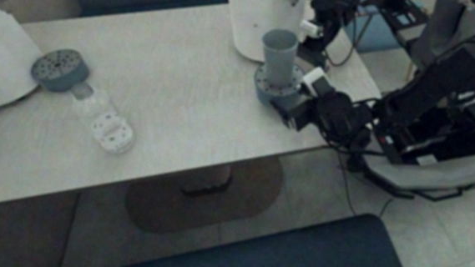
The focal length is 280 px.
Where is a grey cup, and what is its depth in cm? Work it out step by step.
Position in the image: (274, 47)
Endpoints: (280, 28), (280, 86)
Span in pixels = 86 - 28 = 58 px
True span ≈ 12.6 cm
Distance = focal length · true span / span in pixels = 280 · 12.6 / 58 = 60.8 cm
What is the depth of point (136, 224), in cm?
121.5
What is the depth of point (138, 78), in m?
0.782
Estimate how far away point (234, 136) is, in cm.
65.8
